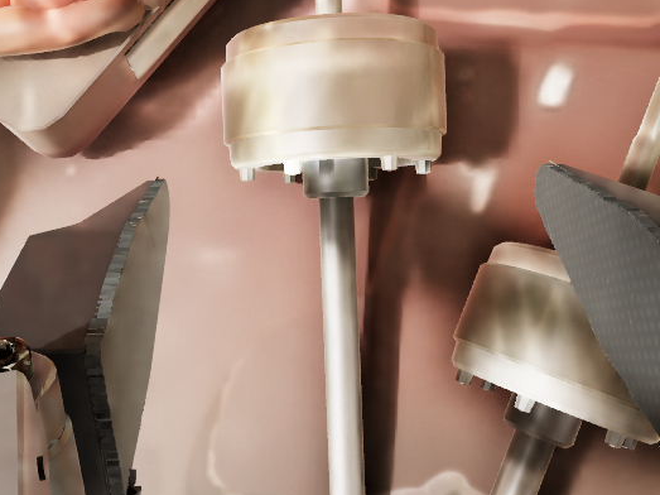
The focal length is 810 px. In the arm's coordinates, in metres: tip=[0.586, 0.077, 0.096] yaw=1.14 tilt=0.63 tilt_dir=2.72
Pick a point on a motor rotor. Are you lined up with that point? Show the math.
Motor rotor: at (278, 80)
Where the gripper would land, going straight down: (334, 217)
Error right in the image ≈ -0.010 m
Error up in the image ≈ 0.023 m
Image right, in the arm's axes = (cos(yaw), sin(yaw)) = (cos(1.14), sin(1.14)) = (0.418, 0.909)
Image up, in the arm's axes = (-sin(yaw), cos(yaw)) = (-0.909, 0.418)
Move = error right × image right + error up × image up = -0.010 × (0.418, 0.909) + 0.023 × (-0.909, 0.418) = (-0.025, 0.001) m
New position = tip + move = (0.586, 0.077) + (-0.025, 0.001) = (0.561, 0.078) m
Distance to move = √((-0.025)² + 0.001²) = 0.025 m
Lined up (within 0.02 m)? 0.025 ≥ 0.02, so no
